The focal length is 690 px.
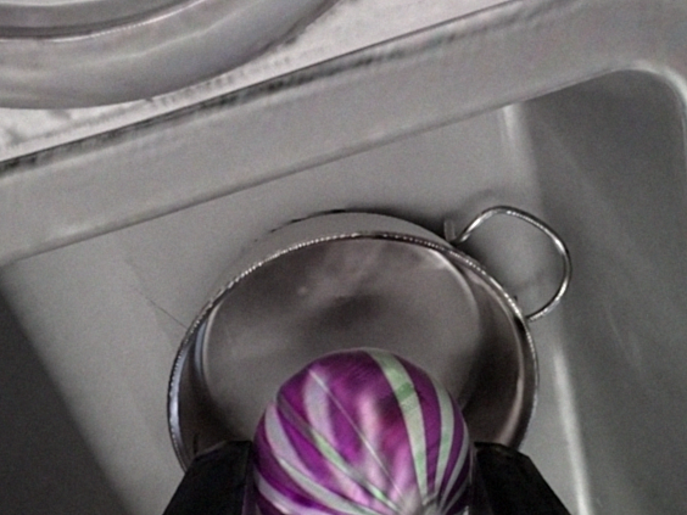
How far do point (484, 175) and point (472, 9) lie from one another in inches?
3.33

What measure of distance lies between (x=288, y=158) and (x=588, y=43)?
50 mm

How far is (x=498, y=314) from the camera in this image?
189 mm

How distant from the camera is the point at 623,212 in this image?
147 mm

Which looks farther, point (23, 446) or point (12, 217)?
point (23, 446)

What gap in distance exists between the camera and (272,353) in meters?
0.196

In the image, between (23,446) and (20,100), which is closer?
(20,100)

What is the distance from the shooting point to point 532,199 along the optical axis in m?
0.189

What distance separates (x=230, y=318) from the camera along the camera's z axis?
191 mm

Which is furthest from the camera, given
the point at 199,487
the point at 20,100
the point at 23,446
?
the point at 23,446

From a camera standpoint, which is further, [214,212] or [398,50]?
[214,212]

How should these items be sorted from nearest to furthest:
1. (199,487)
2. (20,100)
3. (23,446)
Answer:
(20,100) → (199,487) → (23,446)

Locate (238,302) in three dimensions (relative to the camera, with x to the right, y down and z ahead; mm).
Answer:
(-29, 12, 189)

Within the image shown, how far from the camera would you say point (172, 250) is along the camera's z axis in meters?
0.183

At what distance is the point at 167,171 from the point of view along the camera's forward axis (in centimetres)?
10.6

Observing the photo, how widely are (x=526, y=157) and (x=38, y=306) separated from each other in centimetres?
13.7

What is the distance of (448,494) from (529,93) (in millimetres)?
80

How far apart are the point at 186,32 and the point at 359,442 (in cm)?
8.1

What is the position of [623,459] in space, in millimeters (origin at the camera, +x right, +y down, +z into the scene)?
(80, 58, 196)

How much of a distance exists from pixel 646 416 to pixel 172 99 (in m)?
0.137

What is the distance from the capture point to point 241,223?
0.184 metres

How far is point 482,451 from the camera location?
14.3 cm

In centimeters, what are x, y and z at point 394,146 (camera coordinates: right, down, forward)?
(1.3, -2.9, 18.2)
